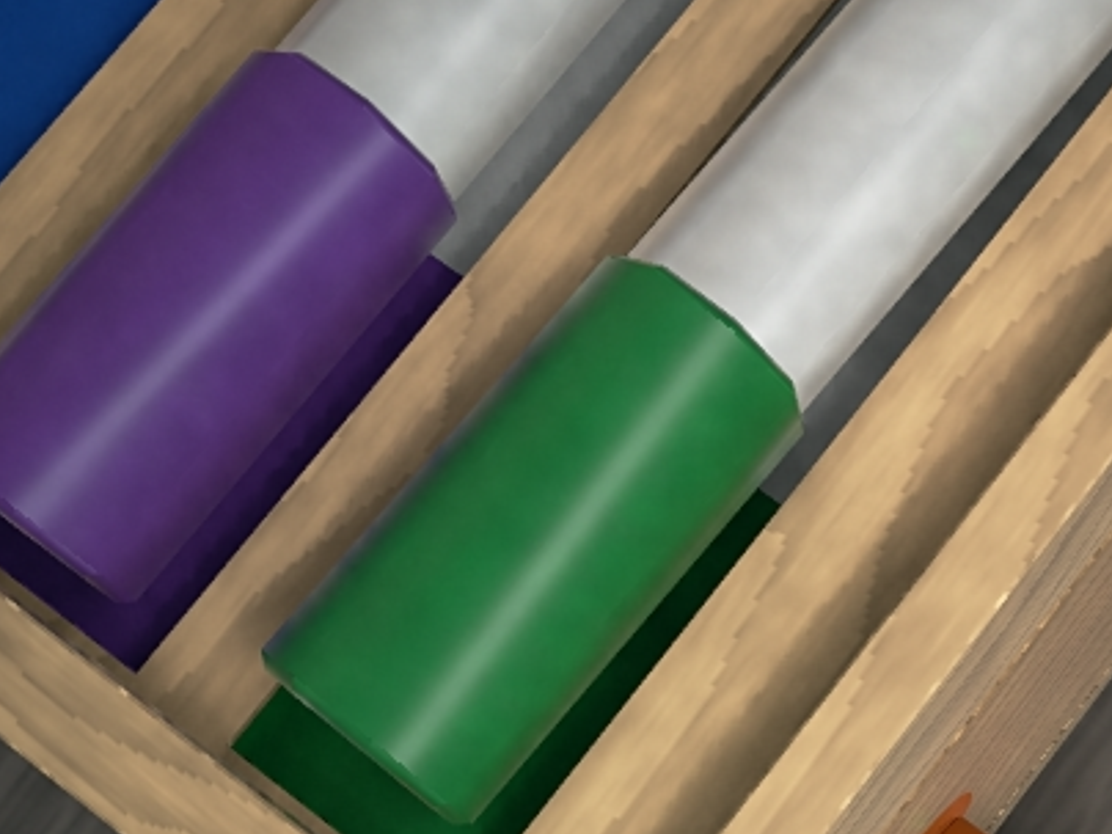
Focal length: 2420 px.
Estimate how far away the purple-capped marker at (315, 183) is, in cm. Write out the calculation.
Real span ≈ 1.9 cm
Edge pixels: (212, 96), (416, 269)
Apparent span = √((416 − 212)² + (269 − 96)²) = 267 px
Depth = focal length × real span ÷ apparent span = 2420 × 1.9 ÷ 267 = 17.2 cm
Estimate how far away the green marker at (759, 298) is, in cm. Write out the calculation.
Real span ≈ 1.7 cm
Edge pixels: (661, 215), (839, 366)
Apparent span = √((839 − 661)² + (366 − 215)²) = 233 px
Depth = focal length × real span ÷ apparent span = 2420 × 1.7 ÷ 233 = 17.7 cm
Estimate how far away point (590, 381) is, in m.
0.17
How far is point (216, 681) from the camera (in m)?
0.18
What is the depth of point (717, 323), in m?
0.17
